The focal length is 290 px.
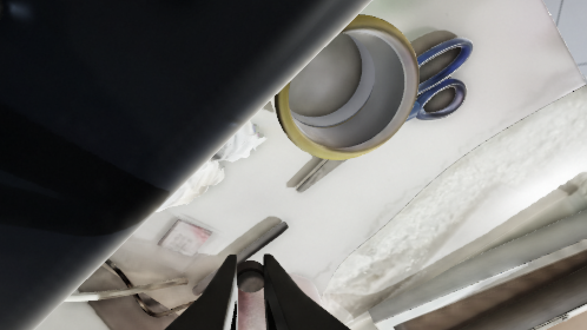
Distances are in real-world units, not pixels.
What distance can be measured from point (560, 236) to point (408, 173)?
0.173 metres

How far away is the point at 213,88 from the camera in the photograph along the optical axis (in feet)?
0.291

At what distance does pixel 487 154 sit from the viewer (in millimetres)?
319

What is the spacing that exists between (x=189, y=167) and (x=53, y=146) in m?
0.046

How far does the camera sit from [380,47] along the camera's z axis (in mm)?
205

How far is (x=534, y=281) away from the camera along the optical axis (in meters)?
0.366

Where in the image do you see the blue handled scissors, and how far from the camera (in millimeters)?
[460, 97], 281 millimeters

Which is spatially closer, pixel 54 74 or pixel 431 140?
pixel 54 74

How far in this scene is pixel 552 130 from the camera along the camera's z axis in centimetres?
31.8

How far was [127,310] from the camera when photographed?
297mm

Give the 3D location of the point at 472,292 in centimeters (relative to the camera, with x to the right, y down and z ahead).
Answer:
(18.2, 13.6, 35.5)

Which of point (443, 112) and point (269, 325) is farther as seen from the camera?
point (443, 112)

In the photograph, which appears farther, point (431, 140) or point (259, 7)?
point (431, 140)

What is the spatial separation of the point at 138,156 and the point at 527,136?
0.348 metres

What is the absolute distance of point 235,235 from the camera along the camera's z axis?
31.5 centimetres

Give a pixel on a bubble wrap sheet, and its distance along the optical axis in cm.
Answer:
(554, 171), 33.6 cm

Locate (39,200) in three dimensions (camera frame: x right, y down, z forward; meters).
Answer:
(-0.094, 0.013, 0.093)

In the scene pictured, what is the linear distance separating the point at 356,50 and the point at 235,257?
0.214 m

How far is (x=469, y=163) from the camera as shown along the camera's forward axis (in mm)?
320
